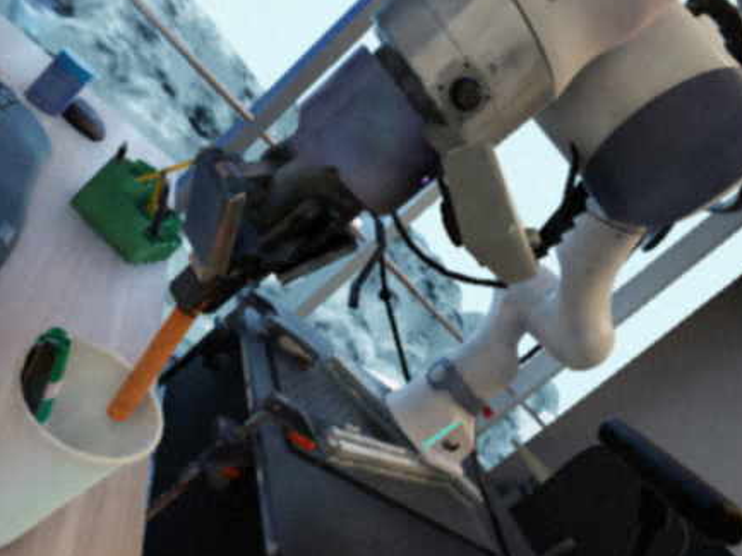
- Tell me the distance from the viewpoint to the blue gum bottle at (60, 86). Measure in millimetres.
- 730 millimeters
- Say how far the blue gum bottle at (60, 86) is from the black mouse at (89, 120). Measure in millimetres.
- 75 millimeters
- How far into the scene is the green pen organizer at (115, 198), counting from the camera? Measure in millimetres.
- 608 millimeters
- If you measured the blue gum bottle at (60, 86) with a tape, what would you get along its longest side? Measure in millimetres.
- 102 millimeters
